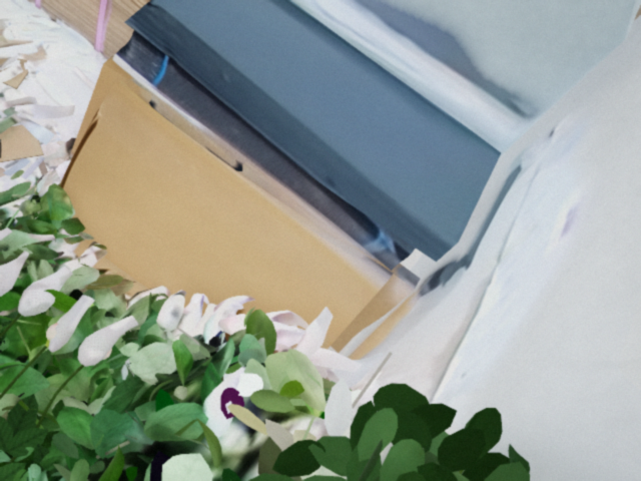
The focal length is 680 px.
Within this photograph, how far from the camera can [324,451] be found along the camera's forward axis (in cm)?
61.5

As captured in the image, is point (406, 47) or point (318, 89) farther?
point (406, 47)

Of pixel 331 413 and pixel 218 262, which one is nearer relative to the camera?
pixel 331 413

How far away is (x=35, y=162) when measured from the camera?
1085 millimetres

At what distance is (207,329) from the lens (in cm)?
86.4

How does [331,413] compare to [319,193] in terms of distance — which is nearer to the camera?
[331,413]

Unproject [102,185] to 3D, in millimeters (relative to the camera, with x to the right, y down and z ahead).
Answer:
(-318, -80, 997)

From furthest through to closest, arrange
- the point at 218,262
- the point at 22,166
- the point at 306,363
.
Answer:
the point at 22,166 → the point at 218,262 → the point at 306,363

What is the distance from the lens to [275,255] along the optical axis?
39.24 inches

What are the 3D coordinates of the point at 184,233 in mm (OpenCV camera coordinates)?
(-197, -9, 992)

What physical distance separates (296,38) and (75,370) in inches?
21.41

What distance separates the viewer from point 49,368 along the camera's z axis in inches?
34.52

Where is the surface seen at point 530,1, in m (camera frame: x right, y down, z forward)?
(0.273, -0.311, 0.888)

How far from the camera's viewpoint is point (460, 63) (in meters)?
0.988

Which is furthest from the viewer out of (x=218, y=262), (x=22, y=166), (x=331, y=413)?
(x=22, y=166)

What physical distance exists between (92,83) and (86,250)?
1.012ft

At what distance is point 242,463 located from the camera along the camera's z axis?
688 millimetres

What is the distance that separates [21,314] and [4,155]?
1.096 ft

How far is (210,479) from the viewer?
1.970 feet

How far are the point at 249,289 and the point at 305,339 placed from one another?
9.18 inches

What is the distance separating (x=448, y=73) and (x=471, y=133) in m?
0.095

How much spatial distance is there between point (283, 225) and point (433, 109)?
0.281m

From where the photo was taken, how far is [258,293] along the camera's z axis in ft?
3.327
